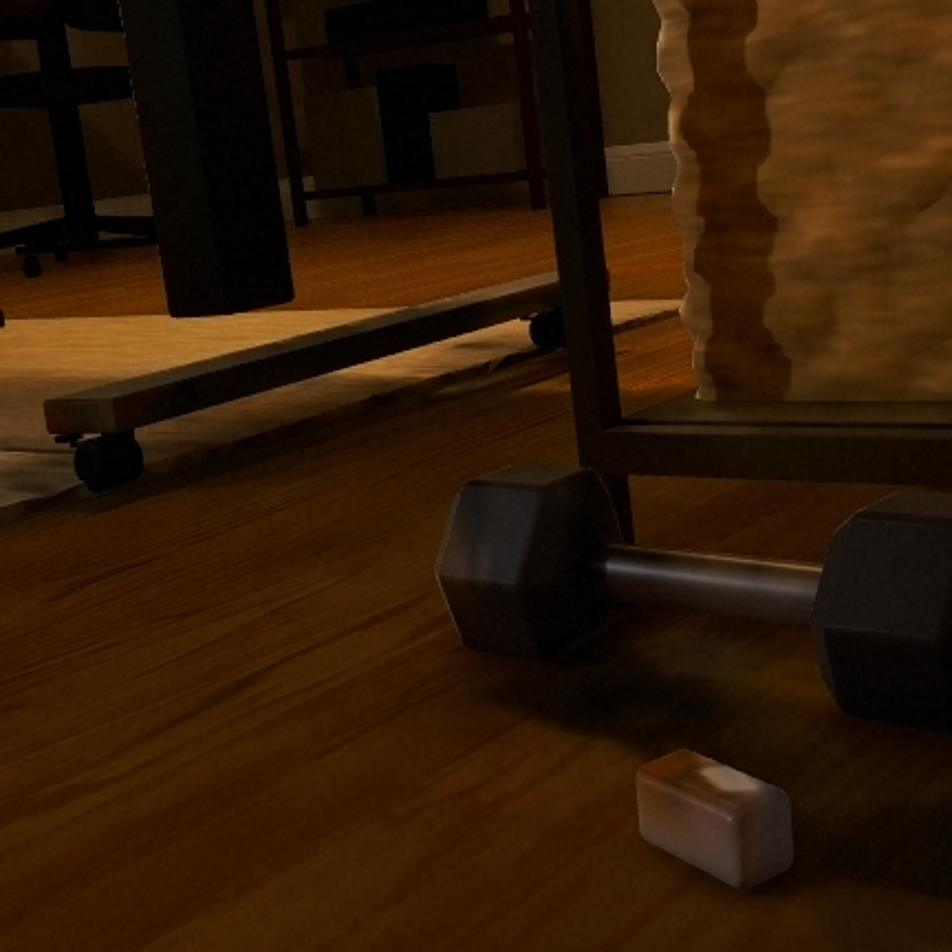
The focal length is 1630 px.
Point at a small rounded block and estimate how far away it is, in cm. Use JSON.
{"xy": [695, 790], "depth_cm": 49.4}
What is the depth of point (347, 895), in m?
0.508
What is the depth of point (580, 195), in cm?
72.3
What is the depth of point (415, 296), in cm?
240.6
